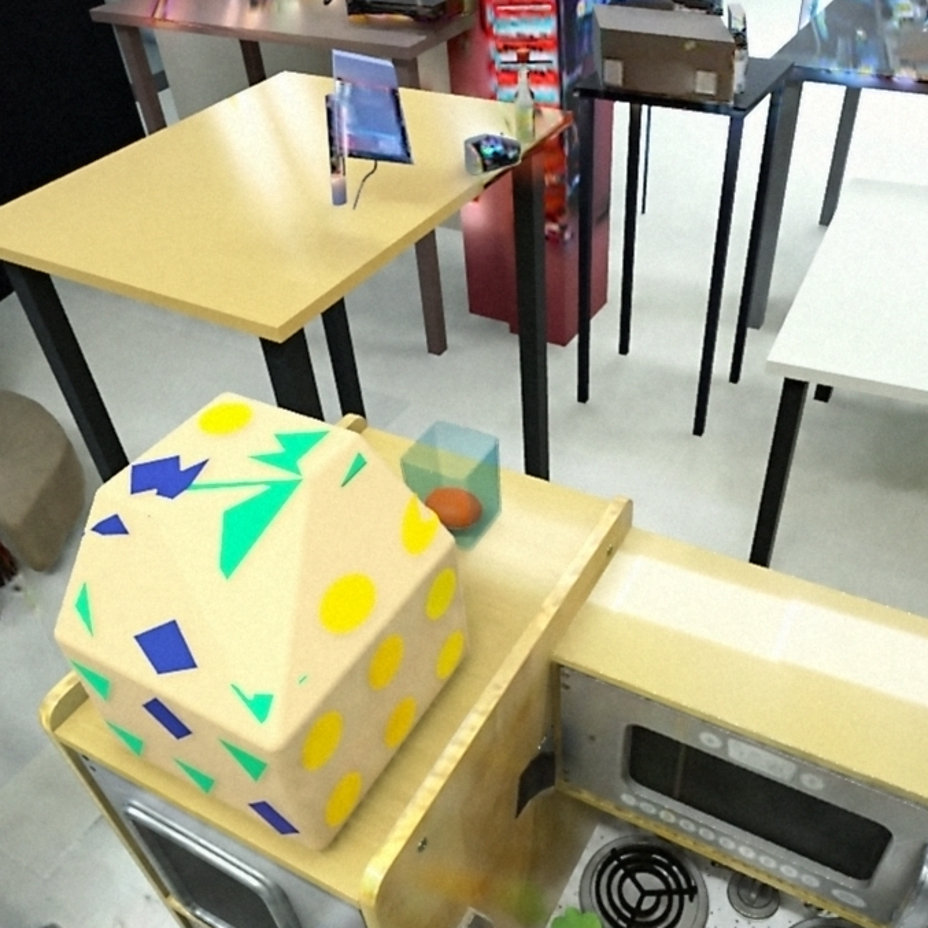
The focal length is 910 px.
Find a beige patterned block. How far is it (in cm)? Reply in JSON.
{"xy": [235, 565], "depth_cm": 50.2}
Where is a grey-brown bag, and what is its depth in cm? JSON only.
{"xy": [47, 498], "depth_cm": 213.7}
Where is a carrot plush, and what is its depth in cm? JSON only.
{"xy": [573, 925], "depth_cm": 93.7}
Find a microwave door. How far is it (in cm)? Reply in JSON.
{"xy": [904, 862], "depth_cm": 62.5}
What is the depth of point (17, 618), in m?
2.102
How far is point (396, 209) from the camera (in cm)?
140.4
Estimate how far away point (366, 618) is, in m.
0.519
